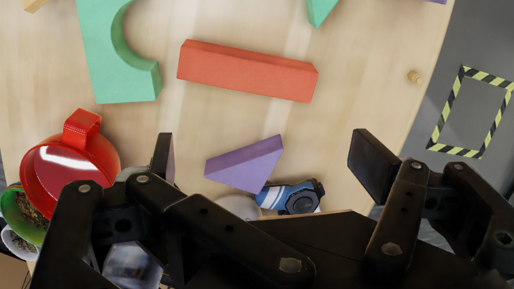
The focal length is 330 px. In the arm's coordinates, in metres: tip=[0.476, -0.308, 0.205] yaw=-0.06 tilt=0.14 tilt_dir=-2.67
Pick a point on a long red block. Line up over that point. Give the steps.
Long red block: at (224, 61)
Where the gripper would land: (249, 39)
Gap right in the image ~ -0.027 m
Gap up in the image ~ -0.016 m
Image right, in the arm's axes = (cos(yaw), sin(yaw)) = (cos(-0.06), sin(-0.06)) = (0.998, -0.060)
Image up, in the arm's axes = (-sin(yaw), cos(yaw)) = (0.060, 0.998)
Move = gap right * image right + gap up * image up = -0.027 * (0.998, -0.060) + (-0.016) * (0.060, 0.998) = (-0.028, -0.014) m
Target = tip + move = (0.476, -0.308) + (-0.028, -0.014) = (0.448, -0.322) m
Distance to move = sqrt((-0.028)**2 + (-0.014)**2) = 0.031 m
Lined up before moving (within 0.02 m)? 0.031 >= 0.02, so no
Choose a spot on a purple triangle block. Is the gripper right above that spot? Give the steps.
Purple triangle block: at (243, 162)
Where the gripper would land: (249, 39)
Gap right in the image ~ -0.002 m
Gap up in the image ~ -0.139 m
Image right, in the arm's axes = (cos(yaw), sin(yaw)) = (cos(-0.06), sin(-0.06)) = (0.998, -0.060)
Image up, in the arm's axes = (-sin(yaw), cos(yaw)) = (0.060, 0.998)
Move = gap right * image right + gap up * image up = -0.002 * (0.998, -0.060) + (-0.139) * (0.060, 0.998) = (-0.010, -0.139) m
Target = tip + move = (0.476, -0.308) + (-0.010, -0.139) = (0.466, -0.447) m
Distance to move = sqrt((-0.010)**2 + (-0.139)**2) = 0.139 m
Lined up (within 0.02 m)? 0.139 >= 0.02, so no
